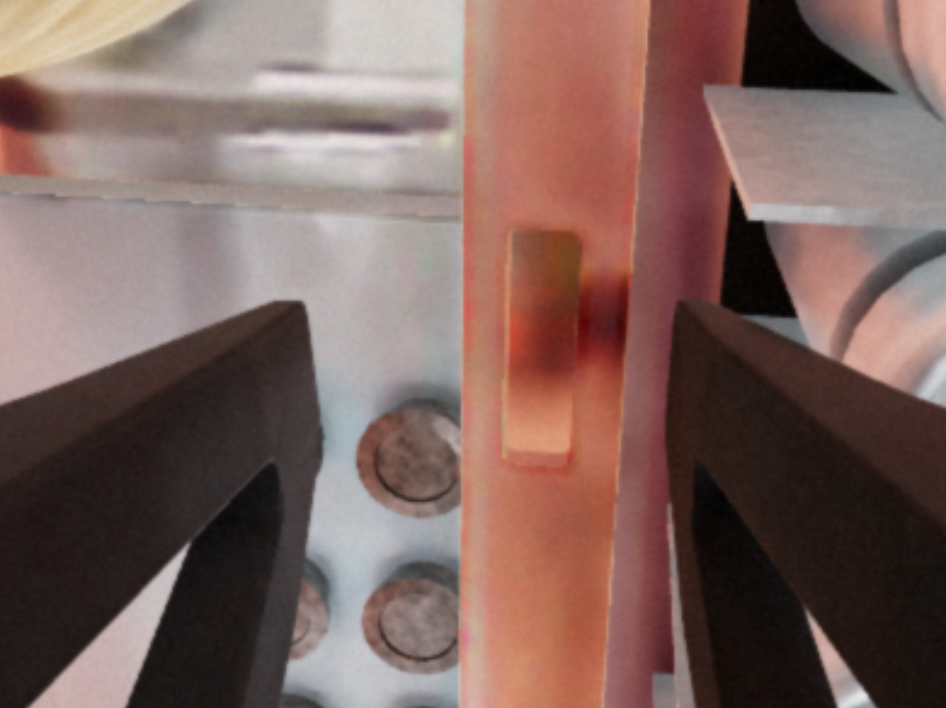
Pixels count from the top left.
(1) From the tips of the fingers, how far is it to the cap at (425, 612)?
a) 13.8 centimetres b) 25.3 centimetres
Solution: a
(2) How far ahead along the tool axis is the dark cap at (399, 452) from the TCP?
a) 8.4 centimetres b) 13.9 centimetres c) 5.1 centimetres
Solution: a
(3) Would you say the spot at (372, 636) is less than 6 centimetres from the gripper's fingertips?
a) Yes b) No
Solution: b
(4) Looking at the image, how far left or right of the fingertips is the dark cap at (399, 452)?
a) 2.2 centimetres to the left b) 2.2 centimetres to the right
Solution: a
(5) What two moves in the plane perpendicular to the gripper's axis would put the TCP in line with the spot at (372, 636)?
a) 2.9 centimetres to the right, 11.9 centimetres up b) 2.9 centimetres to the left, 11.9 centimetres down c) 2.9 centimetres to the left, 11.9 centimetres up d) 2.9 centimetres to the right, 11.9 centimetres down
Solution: b
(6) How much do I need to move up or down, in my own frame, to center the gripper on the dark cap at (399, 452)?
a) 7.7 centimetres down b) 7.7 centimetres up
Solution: a
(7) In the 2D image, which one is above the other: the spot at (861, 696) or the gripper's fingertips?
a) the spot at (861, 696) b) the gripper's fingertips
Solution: b
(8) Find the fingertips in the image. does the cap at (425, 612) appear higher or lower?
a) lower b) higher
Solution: a
